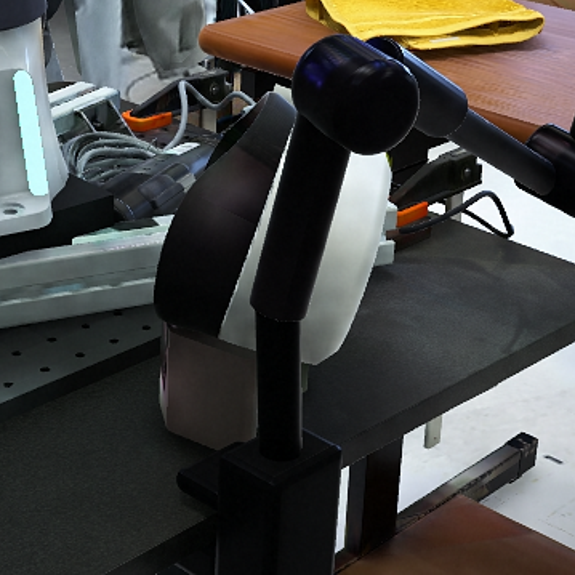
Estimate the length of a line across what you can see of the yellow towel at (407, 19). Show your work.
Real size ≈ 21.8 cm
Opposite edges: (312, 18), (544, 21)
Apparent size = √((544 - 312)² + (21 - 18)²) = 232 px
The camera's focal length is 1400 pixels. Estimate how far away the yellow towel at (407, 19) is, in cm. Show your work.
Depth = focal length × real size / apparent size = 1400 × 21.8 / 232 = 131.6 cm
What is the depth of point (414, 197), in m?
0.99
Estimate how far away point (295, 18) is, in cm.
136.0
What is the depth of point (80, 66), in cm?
185.3
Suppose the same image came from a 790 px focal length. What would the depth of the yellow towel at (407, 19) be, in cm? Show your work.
Depth = focal length × real size / apparent size = 790 × 21.8 / 232 = 74.2 cm
